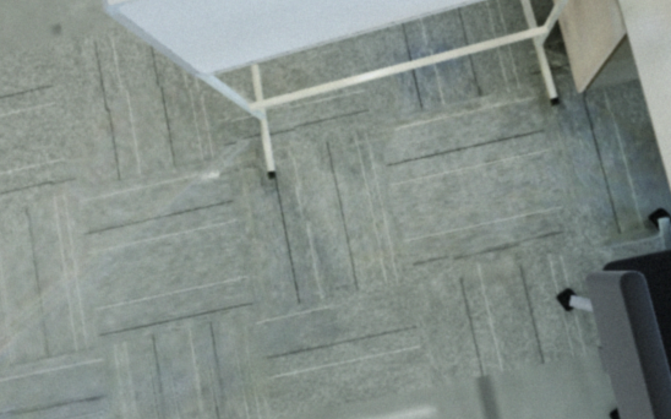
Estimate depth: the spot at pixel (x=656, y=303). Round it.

~213 cm

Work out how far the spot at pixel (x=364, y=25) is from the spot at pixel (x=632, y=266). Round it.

~89 cm

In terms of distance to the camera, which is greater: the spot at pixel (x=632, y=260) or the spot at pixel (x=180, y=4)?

The spot at pixel (x=632, y=260)

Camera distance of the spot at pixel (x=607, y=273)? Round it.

~183 cm

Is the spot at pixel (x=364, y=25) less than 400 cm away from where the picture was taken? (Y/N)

Y

